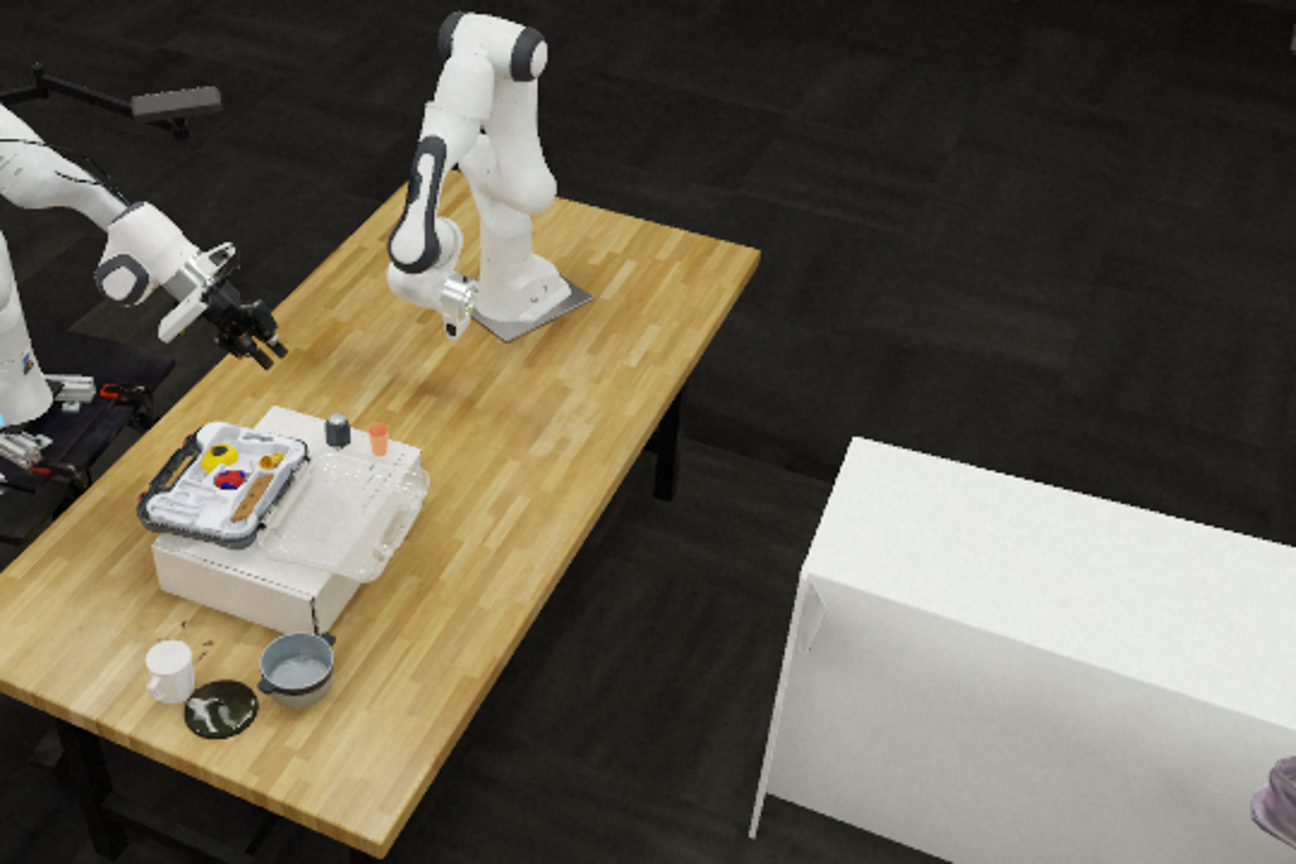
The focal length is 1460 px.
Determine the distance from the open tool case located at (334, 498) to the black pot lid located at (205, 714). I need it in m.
approximately 0.46 m
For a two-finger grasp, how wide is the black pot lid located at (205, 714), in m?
approximately 0.12 m
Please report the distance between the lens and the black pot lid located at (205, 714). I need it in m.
approximately 2.42 m
